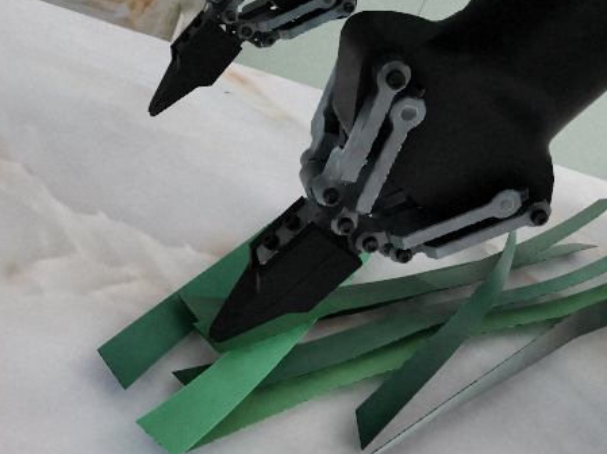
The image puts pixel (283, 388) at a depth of 13.2 inches.
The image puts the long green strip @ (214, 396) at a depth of 11.7 inches.
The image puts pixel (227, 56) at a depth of 18.7 inches.
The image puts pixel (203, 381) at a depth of 11.8 inches.
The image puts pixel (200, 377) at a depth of 11.9 inches.
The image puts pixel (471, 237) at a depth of 11.7 inches.
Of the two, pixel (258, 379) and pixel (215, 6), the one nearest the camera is pixel (258, 379).
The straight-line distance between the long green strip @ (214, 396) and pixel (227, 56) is 9.1 inches.
